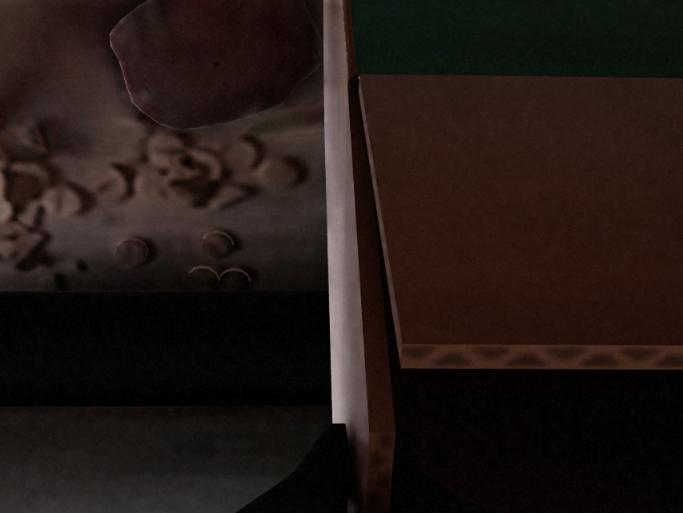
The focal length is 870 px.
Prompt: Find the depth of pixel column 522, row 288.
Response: 0.090 meters

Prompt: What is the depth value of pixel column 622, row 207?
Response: 0.107 meters

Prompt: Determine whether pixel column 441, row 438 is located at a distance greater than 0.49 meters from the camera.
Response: no

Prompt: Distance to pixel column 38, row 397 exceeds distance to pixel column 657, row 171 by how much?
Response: 0.289 meters

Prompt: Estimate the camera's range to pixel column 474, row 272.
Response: 0.093 meters

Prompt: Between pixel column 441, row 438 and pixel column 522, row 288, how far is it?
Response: 0.209 meters

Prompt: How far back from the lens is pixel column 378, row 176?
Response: 0.113 meters

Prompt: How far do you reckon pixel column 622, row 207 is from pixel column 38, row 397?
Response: 0.354 meters

